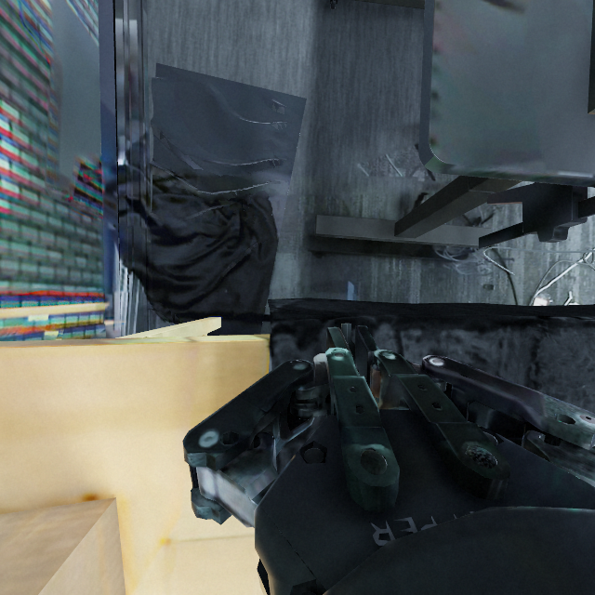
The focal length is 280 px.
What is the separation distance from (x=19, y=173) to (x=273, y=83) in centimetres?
91.5

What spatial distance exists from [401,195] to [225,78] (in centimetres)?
82.4

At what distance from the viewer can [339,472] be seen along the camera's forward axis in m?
0.074

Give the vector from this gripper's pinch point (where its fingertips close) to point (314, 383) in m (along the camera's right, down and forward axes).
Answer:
(-0.021, 0.008, -0.054)

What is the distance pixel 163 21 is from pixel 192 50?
0.155 m

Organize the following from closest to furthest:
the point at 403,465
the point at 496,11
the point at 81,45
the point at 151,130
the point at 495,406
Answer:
the point at 403,465
the point at 495,406
the point at 496,11
the point at 81,45
the point at 151,130

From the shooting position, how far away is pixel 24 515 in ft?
0.598

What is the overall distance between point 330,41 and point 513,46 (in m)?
1.171

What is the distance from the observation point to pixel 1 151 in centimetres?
57.1

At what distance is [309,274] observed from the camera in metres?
1.104

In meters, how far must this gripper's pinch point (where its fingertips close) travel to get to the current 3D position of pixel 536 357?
0.159

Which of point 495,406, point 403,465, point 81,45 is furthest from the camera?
point 81,45

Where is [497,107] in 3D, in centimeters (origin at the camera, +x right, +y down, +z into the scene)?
(18.4, -17.5, 26.1)

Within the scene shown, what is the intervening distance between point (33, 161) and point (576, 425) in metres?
0.949

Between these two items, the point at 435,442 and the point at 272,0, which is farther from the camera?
the point at 272,0

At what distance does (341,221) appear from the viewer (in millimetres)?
987

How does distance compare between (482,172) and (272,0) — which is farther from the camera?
(272,0)

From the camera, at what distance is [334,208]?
1.116m

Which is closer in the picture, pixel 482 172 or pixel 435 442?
pixel 435 442

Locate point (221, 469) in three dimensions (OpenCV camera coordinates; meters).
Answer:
(-0.021, 0.047, 0.078)

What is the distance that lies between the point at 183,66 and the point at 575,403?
4.784ft

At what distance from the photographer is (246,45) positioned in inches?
43.60

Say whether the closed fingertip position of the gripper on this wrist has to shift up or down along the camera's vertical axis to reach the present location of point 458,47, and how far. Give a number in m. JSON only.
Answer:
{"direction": "up", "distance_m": 0.257}

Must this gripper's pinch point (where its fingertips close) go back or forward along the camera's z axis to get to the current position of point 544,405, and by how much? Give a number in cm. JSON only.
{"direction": "back", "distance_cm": 7.9}

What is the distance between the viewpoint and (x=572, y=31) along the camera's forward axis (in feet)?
0.879

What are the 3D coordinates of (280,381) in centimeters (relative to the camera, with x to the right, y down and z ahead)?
(-0.7, 3.2, 10.9)

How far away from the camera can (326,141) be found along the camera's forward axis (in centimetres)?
111.9
